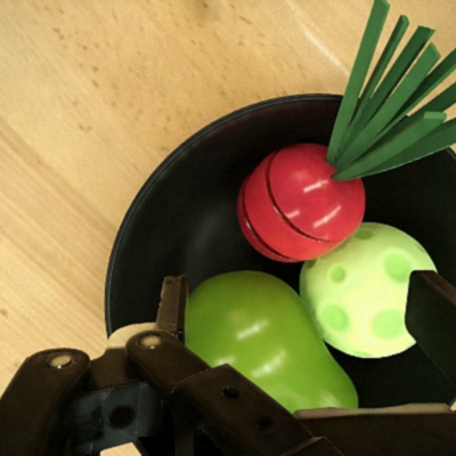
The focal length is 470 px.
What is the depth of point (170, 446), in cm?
10.4
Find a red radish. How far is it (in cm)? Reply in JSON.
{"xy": [361, 148], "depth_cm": 18.0}
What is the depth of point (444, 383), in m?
0.22
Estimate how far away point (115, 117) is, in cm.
23.3
